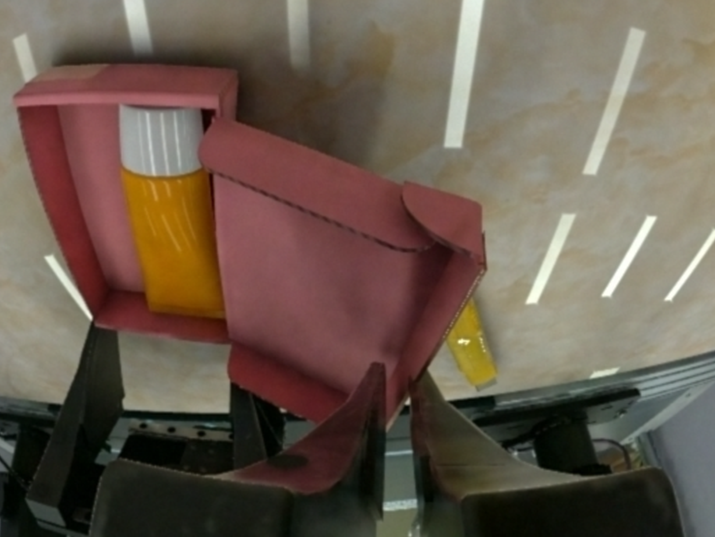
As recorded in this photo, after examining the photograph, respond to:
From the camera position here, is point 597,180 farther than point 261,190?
Yes

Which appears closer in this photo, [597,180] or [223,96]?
[223,96]

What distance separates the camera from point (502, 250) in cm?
19.2

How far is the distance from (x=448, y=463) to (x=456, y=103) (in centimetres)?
12.1

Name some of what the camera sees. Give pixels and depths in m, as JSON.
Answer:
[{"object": "pink box", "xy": [318, 292], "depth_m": 0.141}]

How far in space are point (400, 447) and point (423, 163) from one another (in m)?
0.347

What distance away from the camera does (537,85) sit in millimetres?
127

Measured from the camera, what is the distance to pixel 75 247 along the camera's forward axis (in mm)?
156

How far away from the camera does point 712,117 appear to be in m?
0.126

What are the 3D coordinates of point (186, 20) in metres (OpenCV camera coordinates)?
(-0.060, -0.081, 0.108)

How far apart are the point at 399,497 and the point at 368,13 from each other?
75.4cm

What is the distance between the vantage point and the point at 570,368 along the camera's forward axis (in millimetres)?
303

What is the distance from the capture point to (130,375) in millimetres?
277

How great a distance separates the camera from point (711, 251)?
0.647ft

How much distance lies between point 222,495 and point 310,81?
12.9 cm

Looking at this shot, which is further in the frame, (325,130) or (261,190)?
(325,130)

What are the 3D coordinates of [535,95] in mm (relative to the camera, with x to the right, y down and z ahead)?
(65, -66, 130)

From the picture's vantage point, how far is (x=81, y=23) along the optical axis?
101mm
